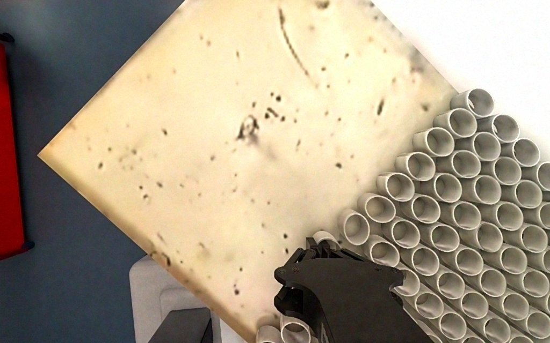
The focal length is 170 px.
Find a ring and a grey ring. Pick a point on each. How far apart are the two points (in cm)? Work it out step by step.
Ring: pixel (428, 168), depth ~ 19.0 cm
Grey ring: pixel (361, 201), depth ~ 19.0 cm
Gap across the image ~ 8.1 cm
Depth gap = 19.0 - 19.0 = 0.0 cm
Distance = sqrt(gap across the image**2 + depth gap**2) = sqrt(8.1**2 + 0.0**2) = 8.1 cm
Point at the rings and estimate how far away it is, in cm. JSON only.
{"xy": [534, 191], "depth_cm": 19.1}
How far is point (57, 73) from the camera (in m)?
0.978
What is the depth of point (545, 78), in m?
0.239
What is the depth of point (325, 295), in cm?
9.9
